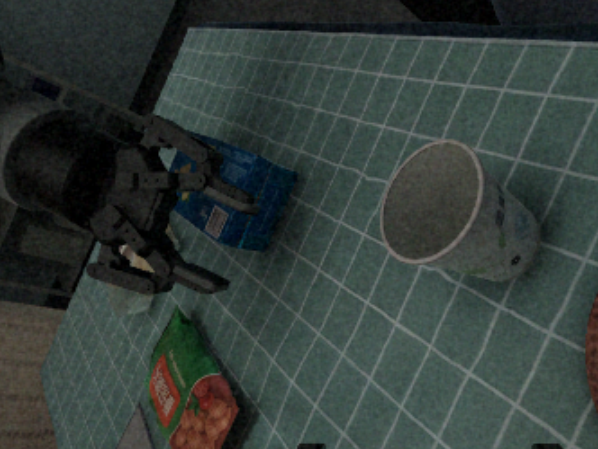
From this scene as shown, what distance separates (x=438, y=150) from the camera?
28.3 cm

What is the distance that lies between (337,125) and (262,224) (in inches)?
4.93

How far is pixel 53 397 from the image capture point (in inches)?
36.57

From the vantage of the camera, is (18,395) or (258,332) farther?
(18,395)

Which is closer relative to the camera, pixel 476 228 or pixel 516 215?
pixel 476 228

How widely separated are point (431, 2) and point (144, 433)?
655 mm

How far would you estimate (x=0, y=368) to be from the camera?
3.648ft

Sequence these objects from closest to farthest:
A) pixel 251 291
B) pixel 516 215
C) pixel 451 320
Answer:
pixel 516 215 < pixel 451 320 < pixel 251 291

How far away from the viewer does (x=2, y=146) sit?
16.76 inches

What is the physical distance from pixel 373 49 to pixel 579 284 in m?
0.327

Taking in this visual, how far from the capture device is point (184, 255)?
706mm

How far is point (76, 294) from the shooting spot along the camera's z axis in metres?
1.014

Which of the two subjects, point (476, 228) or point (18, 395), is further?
point (18, 395)

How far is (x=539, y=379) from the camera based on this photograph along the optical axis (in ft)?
0.871

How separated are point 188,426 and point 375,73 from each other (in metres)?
0.379

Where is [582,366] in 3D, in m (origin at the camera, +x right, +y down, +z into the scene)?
(0.153, 0.077, 0.248)

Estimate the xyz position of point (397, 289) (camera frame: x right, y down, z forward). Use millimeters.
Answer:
(76, 49, 379)

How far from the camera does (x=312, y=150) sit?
536 millimetres

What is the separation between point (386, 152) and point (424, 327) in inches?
6.51

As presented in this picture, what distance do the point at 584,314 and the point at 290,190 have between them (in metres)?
0.340

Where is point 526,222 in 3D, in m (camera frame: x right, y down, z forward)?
(0.134, -0.002, 0.280)

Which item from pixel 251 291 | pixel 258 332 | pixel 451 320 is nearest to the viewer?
pixel 451 320

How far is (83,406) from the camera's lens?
0.812m
